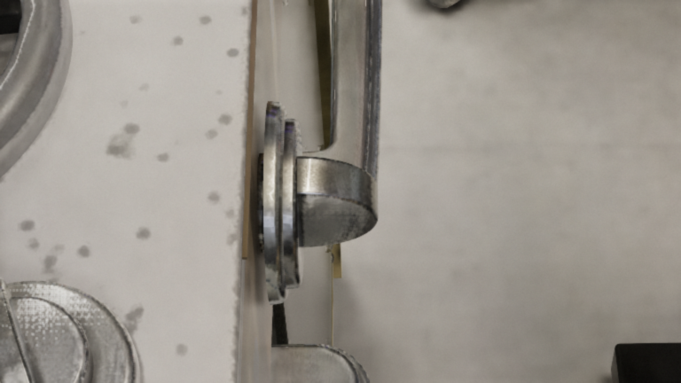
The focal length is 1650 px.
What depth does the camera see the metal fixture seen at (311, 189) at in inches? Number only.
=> 17.2
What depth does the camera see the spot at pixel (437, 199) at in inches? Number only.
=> 43.3
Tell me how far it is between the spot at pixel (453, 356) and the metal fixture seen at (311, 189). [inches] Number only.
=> 23.6
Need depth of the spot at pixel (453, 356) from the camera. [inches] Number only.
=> 40.2
